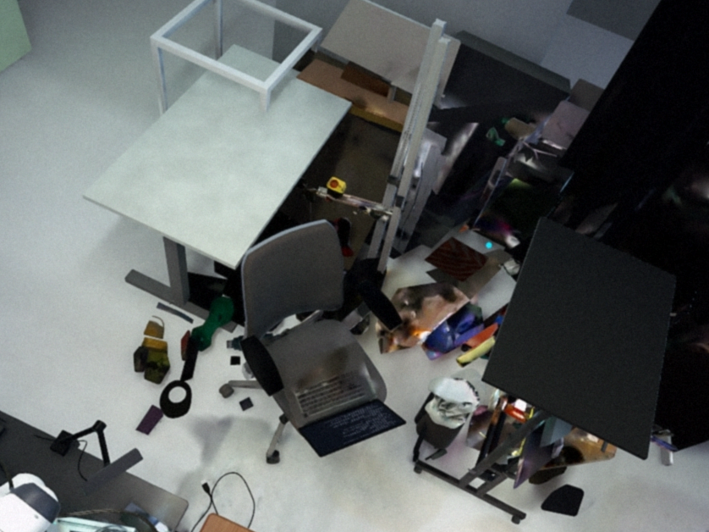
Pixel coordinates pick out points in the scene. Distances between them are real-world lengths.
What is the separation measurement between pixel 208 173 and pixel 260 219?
0.354 meters

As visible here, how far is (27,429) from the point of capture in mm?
1998

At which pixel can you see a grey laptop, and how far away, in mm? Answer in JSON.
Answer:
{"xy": [324, 409], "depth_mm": 2324}

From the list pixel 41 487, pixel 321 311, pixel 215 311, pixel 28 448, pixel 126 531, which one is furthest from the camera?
pixel 215 311

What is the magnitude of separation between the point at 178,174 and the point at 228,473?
138.2cm

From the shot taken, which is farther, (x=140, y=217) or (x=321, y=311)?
(x=321, y=311)

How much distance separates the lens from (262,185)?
9.148ft

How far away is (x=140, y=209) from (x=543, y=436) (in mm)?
1873

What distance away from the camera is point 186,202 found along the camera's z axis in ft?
8.712

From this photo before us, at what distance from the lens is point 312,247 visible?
2.319m

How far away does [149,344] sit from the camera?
9.723ft

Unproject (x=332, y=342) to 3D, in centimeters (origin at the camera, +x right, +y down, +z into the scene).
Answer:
(-9.9, 33.5, 261.6)

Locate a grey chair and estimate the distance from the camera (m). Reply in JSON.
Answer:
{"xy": [276, 287], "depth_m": 2.352}

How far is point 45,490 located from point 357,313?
157.4 centimetres

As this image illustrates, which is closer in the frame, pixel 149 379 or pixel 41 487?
pixel 41 487

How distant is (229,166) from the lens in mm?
2820

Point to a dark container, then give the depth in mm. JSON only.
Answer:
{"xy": [442, 436], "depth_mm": 2809}

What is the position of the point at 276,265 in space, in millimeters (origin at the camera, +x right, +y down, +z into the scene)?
(-297, -1, 2270)

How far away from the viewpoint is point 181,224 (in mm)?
2579

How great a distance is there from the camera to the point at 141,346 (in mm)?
2946
